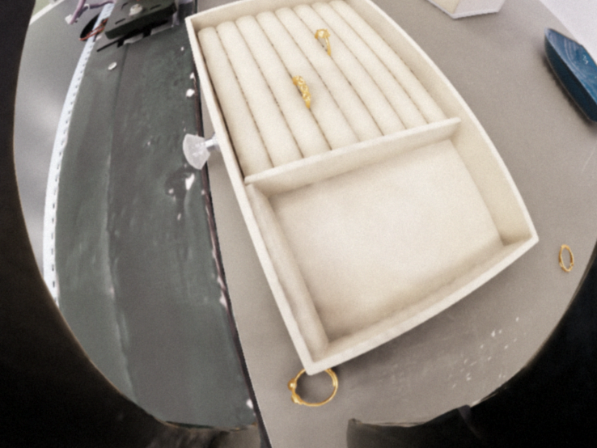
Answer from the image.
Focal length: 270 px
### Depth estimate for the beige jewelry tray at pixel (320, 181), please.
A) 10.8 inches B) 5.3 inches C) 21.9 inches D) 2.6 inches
B

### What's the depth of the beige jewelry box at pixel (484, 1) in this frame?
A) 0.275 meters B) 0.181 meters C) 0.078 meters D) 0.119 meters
B

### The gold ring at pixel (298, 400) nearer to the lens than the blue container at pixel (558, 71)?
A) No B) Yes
B

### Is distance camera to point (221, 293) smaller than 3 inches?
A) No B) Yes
A

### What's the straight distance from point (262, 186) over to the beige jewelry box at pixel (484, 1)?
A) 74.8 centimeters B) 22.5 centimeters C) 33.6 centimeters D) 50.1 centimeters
C

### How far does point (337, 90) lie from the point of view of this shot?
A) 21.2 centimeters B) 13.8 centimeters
B

